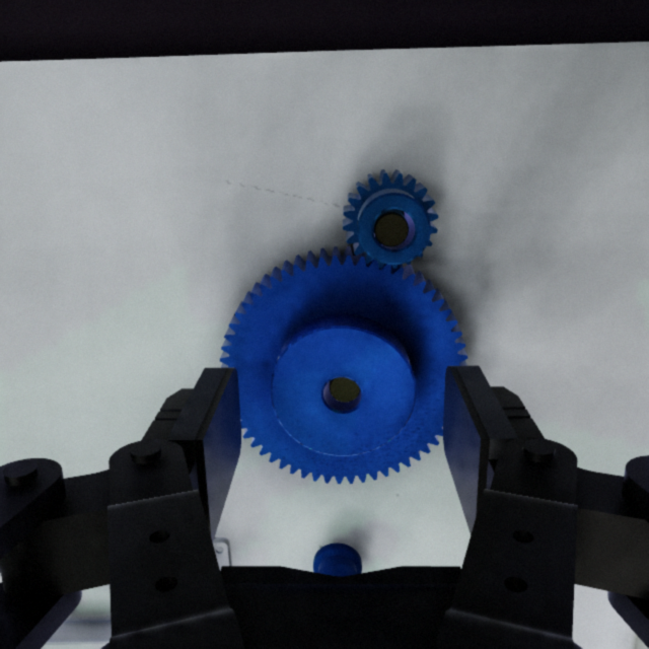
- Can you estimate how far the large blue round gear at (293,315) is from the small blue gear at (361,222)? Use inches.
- 1.2 in
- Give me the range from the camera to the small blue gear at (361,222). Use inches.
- 5.8 in
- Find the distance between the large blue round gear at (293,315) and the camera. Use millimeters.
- 164 mm
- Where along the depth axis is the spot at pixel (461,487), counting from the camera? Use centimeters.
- 13.6 cm
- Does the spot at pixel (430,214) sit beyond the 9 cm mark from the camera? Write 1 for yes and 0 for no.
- 1
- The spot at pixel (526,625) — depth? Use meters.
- 0.068 m
